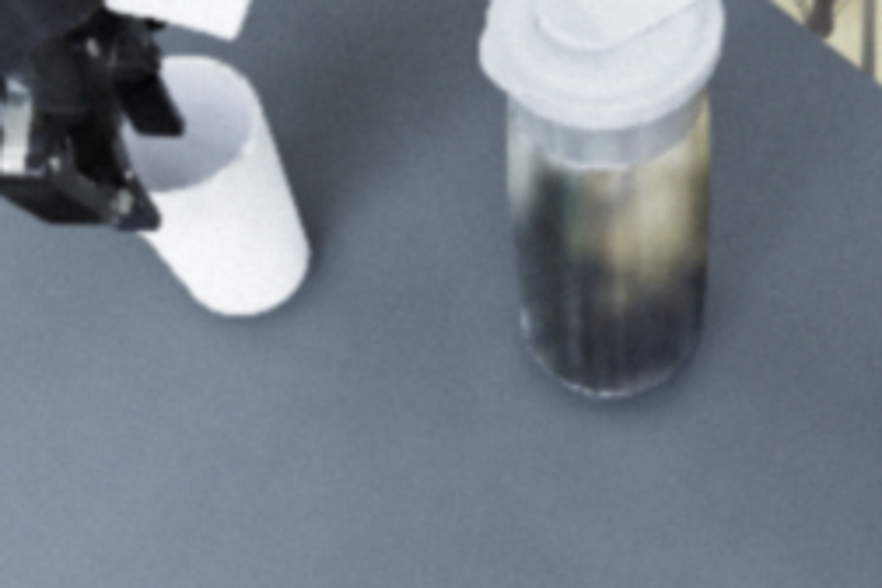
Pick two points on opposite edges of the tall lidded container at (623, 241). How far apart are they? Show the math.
Actual span ≈ 8.6 cm
Opposite edges: (514, 241), (707, 241)
Span in pixels = 707 − 514 = 193 px
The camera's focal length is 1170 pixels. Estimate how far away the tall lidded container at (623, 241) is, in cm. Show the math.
Depth = focal length × actual span / span in pixels = 1170 × 8.6 / 193 = 52.1 cm
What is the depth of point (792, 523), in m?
0.579
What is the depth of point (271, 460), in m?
0.611
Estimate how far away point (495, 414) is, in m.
0.615
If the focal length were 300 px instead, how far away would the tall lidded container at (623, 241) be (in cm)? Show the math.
Depth = focal length × actual span / span in pixels = 300 × 8.6 / 193 = 13.4 cm
